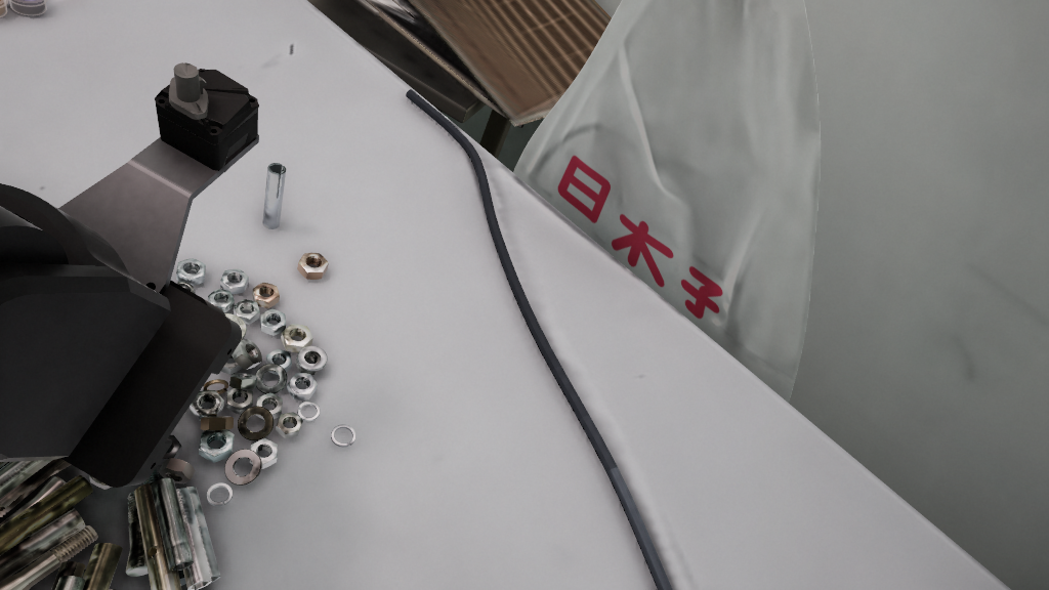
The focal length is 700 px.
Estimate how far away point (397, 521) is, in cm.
35.6
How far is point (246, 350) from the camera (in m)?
0.373
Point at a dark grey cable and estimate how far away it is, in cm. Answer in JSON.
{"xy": [652, 558], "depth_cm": 38.3}
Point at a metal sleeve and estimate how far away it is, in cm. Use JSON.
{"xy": [166, 520], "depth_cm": 29.8}
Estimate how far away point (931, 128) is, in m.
0.794
